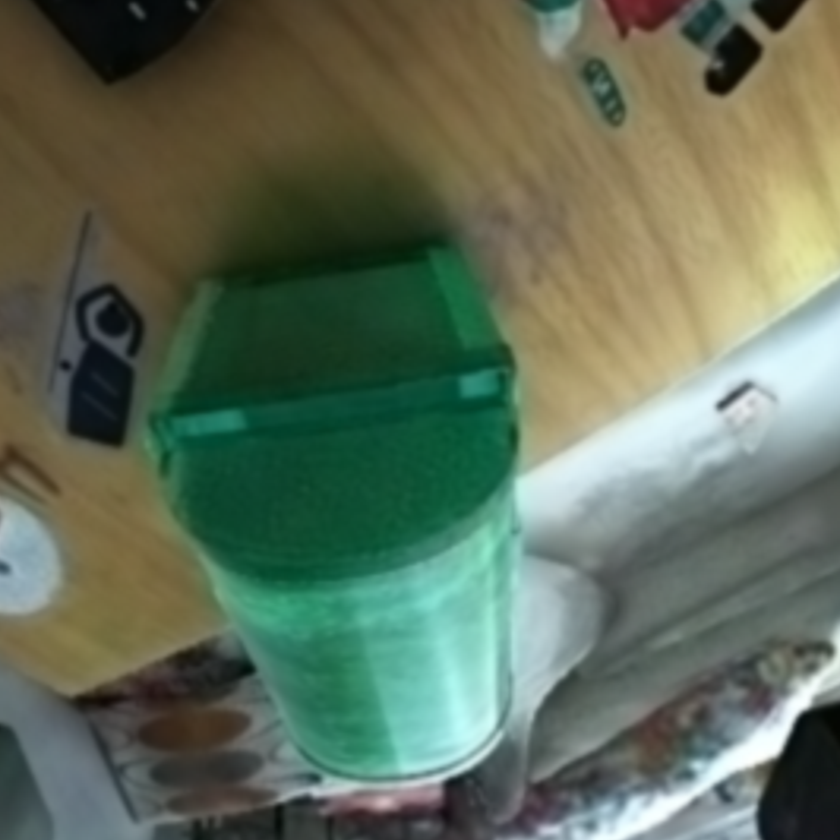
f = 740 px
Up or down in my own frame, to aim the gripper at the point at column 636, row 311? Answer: In the gripper's own frame, the vertical direction toward the point at column 636, row 311 is up.
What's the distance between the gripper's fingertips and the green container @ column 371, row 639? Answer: Distance from the fingertips to the green container @ column 371, row 639: 7.0 centimeters.
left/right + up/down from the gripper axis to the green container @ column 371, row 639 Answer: In the gripper's own frame, pointing the fingers straight at the green container @ column 371, row 639 calls for a shift of 0.4 centimeters to the left and 3.5 centimeters down.
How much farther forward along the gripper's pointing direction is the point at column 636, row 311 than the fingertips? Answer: The along-axis distance from the fingertips to the point at column 636, row 311 works out to 15.4 centimeters.
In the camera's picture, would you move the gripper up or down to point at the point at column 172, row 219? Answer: To line up on the point at column 172, row 219, the camera view shows the gripper should go up.
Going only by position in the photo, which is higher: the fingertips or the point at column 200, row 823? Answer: The fingertips are higher in the photo.
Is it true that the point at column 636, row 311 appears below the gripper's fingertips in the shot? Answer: No.
